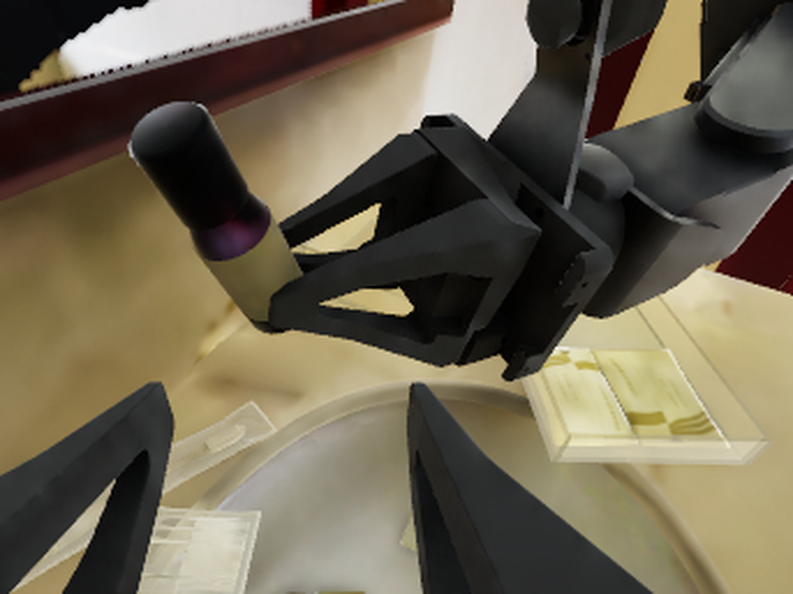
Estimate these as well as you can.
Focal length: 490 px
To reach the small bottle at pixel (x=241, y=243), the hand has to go left.
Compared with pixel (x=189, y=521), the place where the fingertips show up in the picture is higher.
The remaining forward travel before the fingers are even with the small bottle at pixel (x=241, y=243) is 4.4cm.
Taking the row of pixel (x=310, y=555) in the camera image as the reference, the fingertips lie above it.
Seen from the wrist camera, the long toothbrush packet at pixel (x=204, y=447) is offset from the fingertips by 8.5cm left.
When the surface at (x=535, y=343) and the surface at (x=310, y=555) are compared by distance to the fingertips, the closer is the surface at (x=535, y=343).
